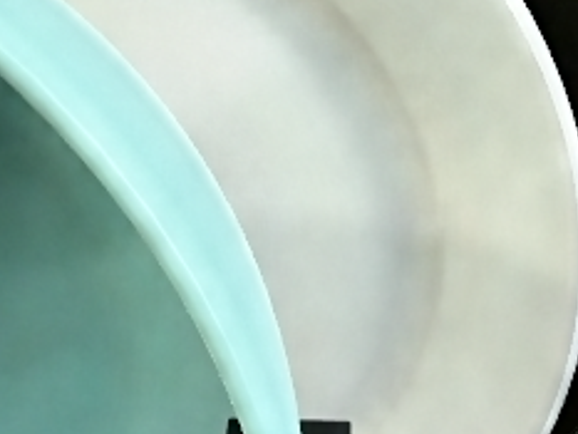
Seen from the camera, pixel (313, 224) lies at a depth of 269 mm.
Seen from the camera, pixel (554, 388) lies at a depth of 262 mm.
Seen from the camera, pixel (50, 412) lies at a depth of 228 mm.
